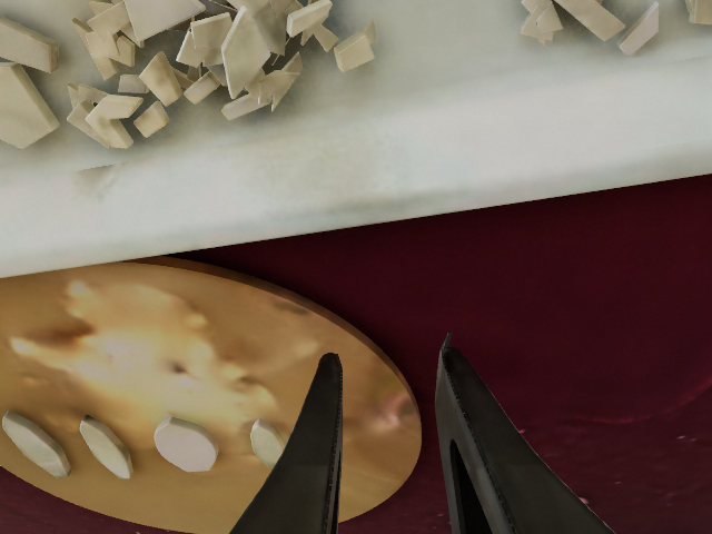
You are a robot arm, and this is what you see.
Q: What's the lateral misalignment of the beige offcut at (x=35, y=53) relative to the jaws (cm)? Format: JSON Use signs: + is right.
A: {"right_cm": -7.9}
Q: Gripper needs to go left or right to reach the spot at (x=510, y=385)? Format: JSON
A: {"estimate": "right"}
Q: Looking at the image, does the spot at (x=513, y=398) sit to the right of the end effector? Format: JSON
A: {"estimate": true}
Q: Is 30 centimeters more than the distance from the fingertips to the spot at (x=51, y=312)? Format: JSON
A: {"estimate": true}
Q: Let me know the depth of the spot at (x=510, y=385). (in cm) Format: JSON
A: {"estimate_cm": 18.4}
